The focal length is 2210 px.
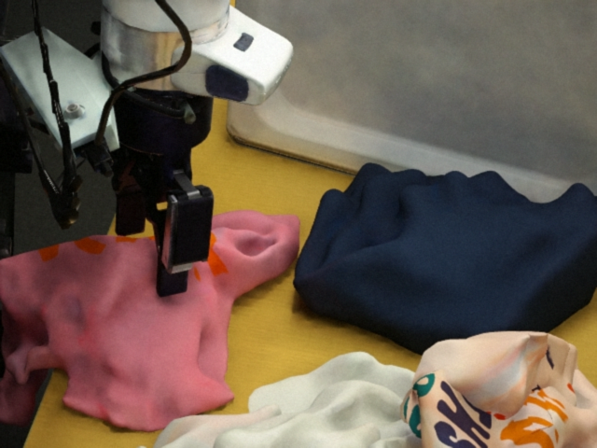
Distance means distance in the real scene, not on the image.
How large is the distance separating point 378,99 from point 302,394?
1.004 feet

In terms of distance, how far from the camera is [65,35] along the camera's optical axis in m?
3.420

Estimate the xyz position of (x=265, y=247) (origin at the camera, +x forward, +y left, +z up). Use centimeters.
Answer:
(171.4, 2.6, -1.8)

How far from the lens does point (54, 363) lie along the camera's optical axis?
5.222ft

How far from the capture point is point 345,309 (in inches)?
65.19

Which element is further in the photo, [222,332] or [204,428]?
[222,332]

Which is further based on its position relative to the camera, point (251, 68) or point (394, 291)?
point (394, 291)

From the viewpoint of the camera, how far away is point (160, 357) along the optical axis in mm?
1568

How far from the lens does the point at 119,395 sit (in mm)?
1557

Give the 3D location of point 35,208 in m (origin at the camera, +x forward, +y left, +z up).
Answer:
(3.036, 0.360, 0.021)

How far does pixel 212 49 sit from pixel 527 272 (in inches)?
12.51

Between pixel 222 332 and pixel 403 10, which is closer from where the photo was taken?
pixel 222 332

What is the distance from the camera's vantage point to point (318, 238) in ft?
5.572

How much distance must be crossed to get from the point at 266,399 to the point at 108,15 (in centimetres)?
30.4

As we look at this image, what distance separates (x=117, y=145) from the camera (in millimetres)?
1471

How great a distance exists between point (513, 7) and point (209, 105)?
0.293 meters

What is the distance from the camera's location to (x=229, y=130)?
6.096 ft
